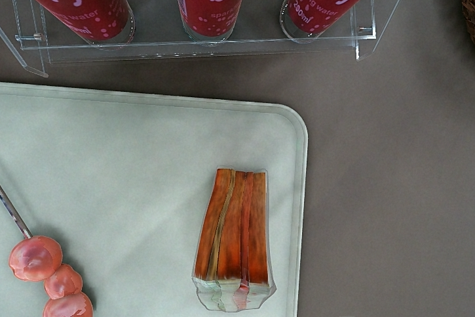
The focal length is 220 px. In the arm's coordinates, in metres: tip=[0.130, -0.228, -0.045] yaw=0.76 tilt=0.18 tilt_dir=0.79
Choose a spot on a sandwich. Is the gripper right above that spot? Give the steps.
Sandwich: pixel (222, 270)
Going straight down, the gripper lands at: (233, 289)
Error right in the picture ≈ -0.007 m
Error up in the picture ≈ 0.018 m
Picture right, in the arm's axes = (cos(yaw), sin(yaw)) = (cos(0.76), sin(0.76)) = (0.725, 0.689)
Picture up, in the arm's axes = (-sin(yaw), cos(yaw)) = (-0.689, 0.725)
Move = error right · picture right + error up · picture up = -0.007 · (0.725, 0.689) + 0.018 · (-0.689, 0.725) = (-0.017, 0.008) m
New position = tip + move = (0.130, -0.228) + (-0.017, 0.008) = (0.113, -0.220) m
Length of the move = √((-0.017)² + 0.008²) = 0.019 m
Lined up (within 0.02 m)? 0.019 < 0.02, so yes
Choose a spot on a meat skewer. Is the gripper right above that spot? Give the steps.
Meat skewer: pixel (45, 262)
Going straight down, the gripper lands at: (233, 289)
Error right in the picture ≈ -0.141 m
Error up in the picture ≈ -0.013 m (measured in the arm's xy plane; from this camera angle, the point appears above the landing spot)
Picture right, in the arm's axes = (cos(yaw), sin(yaw)) = (cos(0.76), sin(0.76)) = (0.725, 0.689)
Picture up, in the arm's axes = (-sin(yaw), cos(yaw)) = (-0.689, 0.725)
Move = error right · picture right + error up · picture up = -0.141 · (0.725, 0.689) + (-0.013) · (-0.689, 0.725) = (-0.093, -0.107) m
New position = tip + move = (0.130, -0.228) + (-0.093, -0.107) = (0.037, -0.335) m
Length of the move = √((-0.093)² + (-0.107)²) = 0.142 m
Lined up (within 0.02 m)? 0.142 ≥ 0.02, so no
